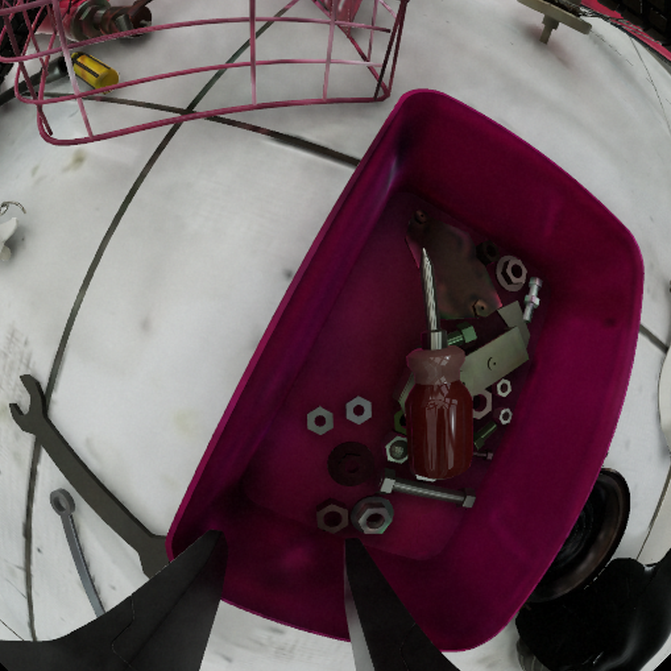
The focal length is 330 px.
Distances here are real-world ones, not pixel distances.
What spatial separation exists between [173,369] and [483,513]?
6.90 inches

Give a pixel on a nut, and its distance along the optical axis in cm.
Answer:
[376, 504], 14.8 cm

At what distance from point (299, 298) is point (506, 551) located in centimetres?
14.4

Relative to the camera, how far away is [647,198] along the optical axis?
0.654ft

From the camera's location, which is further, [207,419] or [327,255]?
[207,419]

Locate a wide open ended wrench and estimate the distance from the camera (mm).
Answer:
(152, 559), 135 mm

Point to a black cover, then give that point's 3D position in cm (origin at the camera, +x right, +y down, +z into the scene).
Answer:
(529, 629), at (13.6, 20.9, 13.7)

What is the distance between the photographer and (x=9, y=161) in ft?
0.480

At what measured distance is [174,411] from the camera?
14.9 cm

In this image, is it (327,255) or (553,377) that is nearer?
(327,255)

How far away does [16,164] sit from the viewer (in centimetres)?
14.7

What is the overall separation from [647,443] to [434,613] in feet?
0.745

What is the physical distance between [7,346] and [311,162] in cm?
23.0

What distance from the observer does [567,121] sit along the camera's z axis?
194 millimetres

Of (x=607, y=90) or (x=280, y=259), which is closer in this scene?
(x=280, y=259)

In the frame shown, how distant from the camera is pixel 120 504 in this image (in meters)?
0.139

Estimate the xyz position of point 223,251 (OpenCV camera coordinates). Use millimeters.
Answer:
(-57, -43, 158)

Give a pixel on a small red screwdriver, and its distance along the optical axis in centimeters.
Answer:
(431, 409), 12.1 centimeters

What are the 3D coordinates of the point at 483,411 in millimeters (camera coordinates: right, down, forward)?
(75, 40, 154)

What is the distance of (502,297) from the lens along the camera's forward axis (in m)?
0.168

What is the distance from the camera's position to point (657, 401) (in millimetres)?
180
